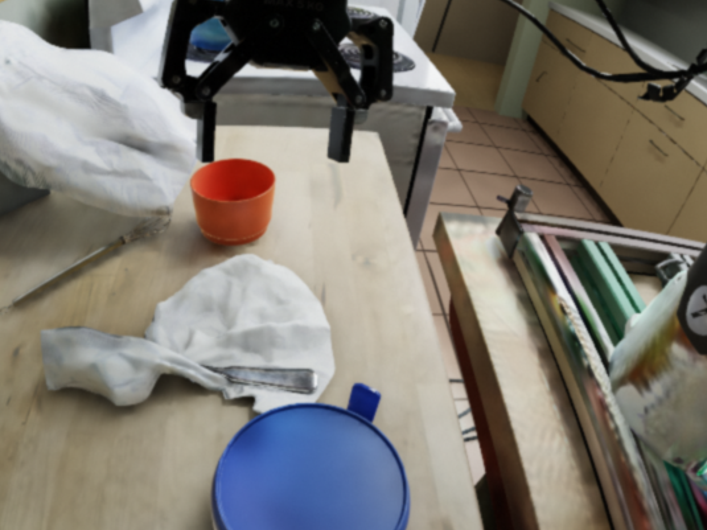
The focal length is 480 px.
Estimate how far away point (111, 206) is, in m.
0.37
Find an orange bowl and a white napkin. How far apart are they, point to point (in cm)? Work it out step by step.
Orange bowl: pixel (233, 188), depth ≈ 43.7 cm
White napkin: pixel (202, 328), depth ≈ 34.0 cm
Difference across the image ≈ 13.1 cm
Depth difference = 43.7 - 34.0 = 9.7 cm
Total distance = √(difference across the image² + depth difference²) = √(13.1² + 9.7²) = 16.3 cm
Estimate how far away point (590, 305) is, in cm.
41.6
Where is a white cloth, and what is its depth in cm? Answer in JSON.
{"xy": [13, 91], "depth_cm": 32.3}
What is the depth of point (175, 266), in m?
0.39
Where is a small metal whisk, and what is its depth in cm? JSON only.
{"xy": [81, 262], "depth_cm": 36.4}
